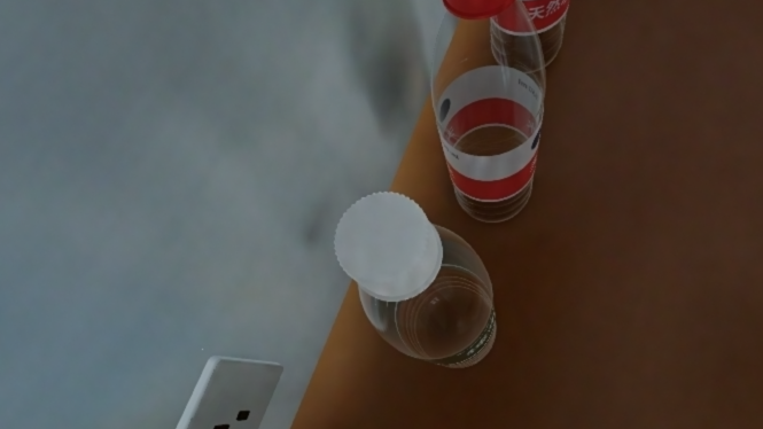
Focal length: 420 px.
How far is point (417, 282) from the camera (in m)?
0.135
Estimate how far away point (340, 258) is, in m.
0.129
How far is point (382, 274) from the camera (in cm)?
12.3
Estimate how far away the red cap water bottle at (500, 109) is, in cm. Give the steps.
Real size ≈ 6.1 cm
Edge pixels: (436, 122), (543, 102)
Size in the image = √((543 - 436)² + (122 - 102)²) = 109 px
Depth = focal length · real size / size in the image = 420 · 6.1 / 109 = 23.5 cm
